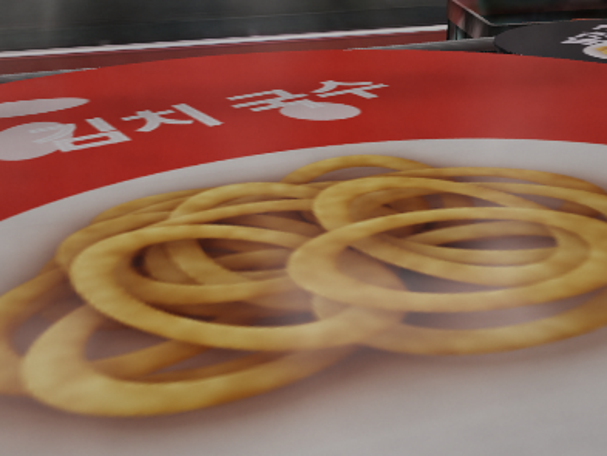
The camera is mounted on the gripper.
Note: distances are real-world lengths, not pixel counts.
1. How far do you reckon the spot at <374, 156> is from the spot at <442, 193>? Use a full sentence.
A string stretched from the spot at <374, 156> to the spot at <442, 193> would measure 1.1 cm.
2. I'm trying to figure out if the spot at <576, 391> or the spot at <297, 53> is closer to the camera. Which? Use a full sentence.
Depth-wise, of the spot at <576, 391> and the spot at <297, 53>, the nearer is the spot at <576, 391>.
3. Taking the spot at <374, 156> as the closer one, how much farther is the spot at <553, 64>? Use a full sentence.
The depth of the spot at <553, 64> exceeds that of the spot at <374, 156> by 3.4 cm.
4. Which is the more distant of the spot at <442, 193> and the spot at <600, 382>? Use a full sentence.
For the spot at <442, 193> versus the spot at <600, 382>, the deeper object is the spot at <442, 193>.
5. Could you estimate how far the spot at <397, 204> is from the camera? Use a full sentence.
The spot at <397, 204> appears at a camera distance of 6.0 cm.
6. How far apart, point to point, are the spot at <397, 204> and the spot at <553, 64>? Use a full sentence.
The vector from the spot at <397, 204> to the spot at <553, 64> has a length of 5.5 cm.
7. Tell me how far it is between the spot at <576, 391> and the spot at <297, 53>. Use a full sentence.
The real-world distance between the spot at <576, 391> and the spot at <297, 53> is approximately 8.9 cm.
